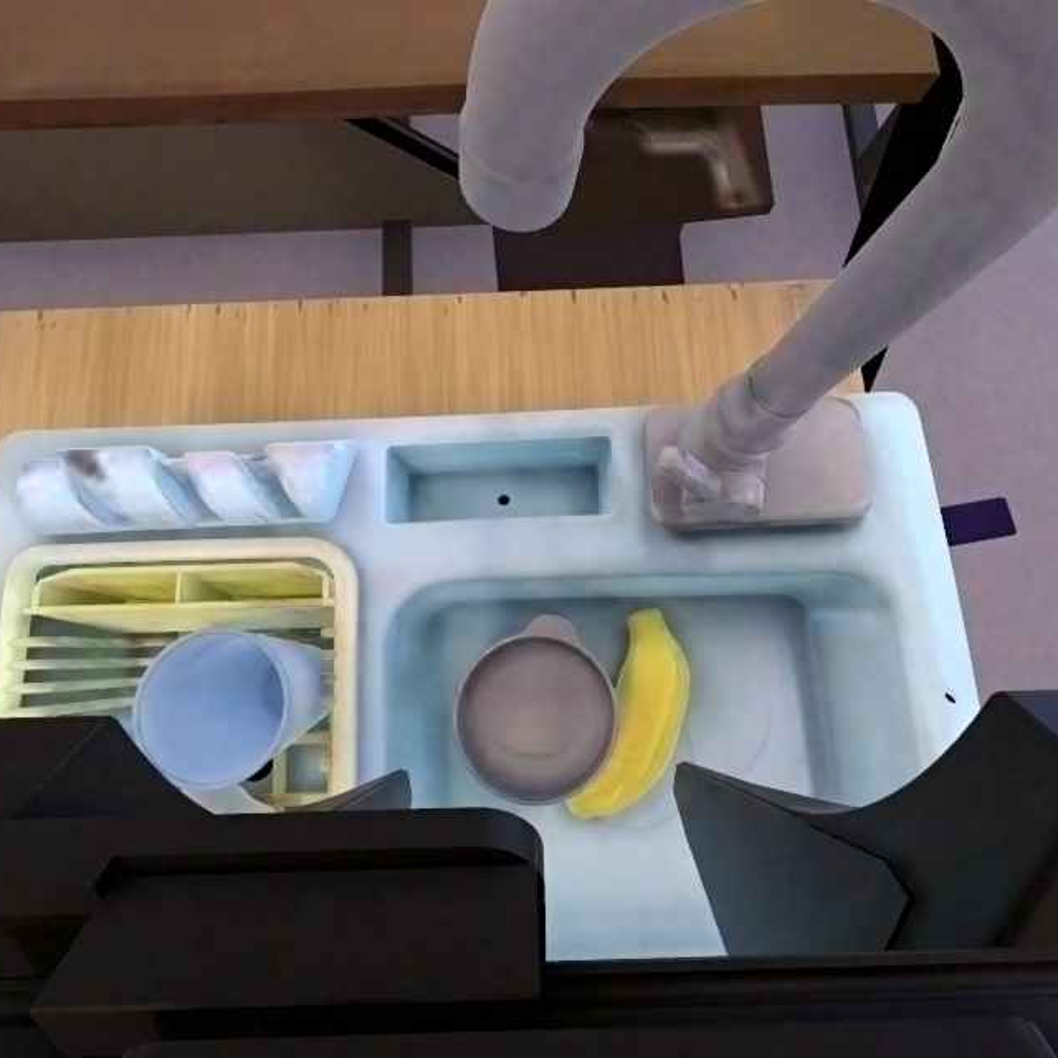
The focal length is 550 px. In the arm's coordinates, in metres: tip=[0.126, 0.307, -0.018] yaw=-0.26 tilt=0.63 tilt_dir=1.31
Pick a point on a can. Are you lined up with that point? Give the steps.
Can: at (557, 698)
Where the gripper would land if lowered straight down: (538, 734)
Offset right in the picture ≈ 0.009 m
Offset up in the picture ≈ 0.014 m
Picture right, in the arm's axes = (cos(yaw), sin(yaw)) = (cos(-0.26), sin(-0.26)) = (0.966, -0.257)
Picture up, in the arm's axes = (-sin(yaw), cos(yaw)) = (0.257, 0.966)
Move = offset right × picture right + offset up × picture up = 0.009 × (0.966, -0.257) + 0.014 × (0.257, 0.966) = (0.012, 0.011) m
Target = tip + move = (0.126, 0.307) + (0.012, 0.011) = (0.138, 0.318) m
Length of the move = √(0.012² + 0.011²) = 0.016 m
Lined up (within 0.02 m)? 0.016 < 0.02, so yes
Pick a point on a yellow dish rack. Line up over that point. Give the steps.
Yellow dish rack: at (240, 604)
Where the gripper would land if lowered straight down: (538, 734)
Offset right in the picture ≈ -0.111 m
Offset up in the picture ≈ 0.053 m
Picture right, in the arm's axes = (cos(yaw), sin(yaw)) = (cos(-0.26), sin(-0.26)) = (0.966, -0.257)
Picture up, in the arm's axes = (-sin(yaw), cos(yaw)) = (0.257, 0.966)
Move = offset right × picture right + offset up × picture up = -0.111 × (0.966, -0.257) + 0.053 × (0.257, 0.966) = (-0.094, 0.080) m
Target = tip + move = (0.126, 0.307) + (-0.094, 0.080) = (0.032, 0.387) m
Length of the move = √((-0.094)² + 0.080²) = 0.123 m
Lined up to begin with (within 0.02 m)? 0.123 ≥ 0.02, so no
